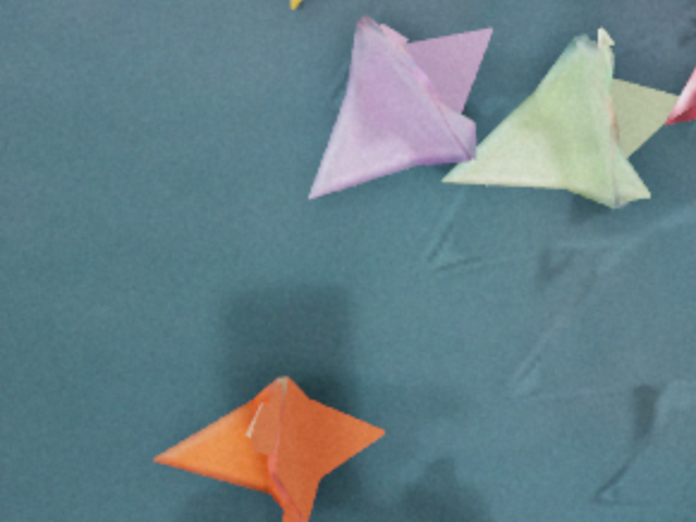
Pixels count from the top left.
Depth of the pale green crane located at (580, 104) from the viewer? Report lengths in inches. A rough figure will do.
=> 6 in
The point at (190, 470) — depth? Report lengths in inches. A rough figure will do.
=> 8 in
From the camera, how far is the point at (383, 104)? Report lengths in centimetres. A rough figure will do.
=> 17 cm
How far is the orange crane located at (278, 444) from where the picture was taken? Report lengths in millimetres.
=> 165 mm
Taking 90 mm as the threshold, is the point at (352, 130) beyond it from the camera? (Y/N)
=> Y
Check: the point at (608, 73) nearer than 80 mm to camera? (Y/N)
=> N
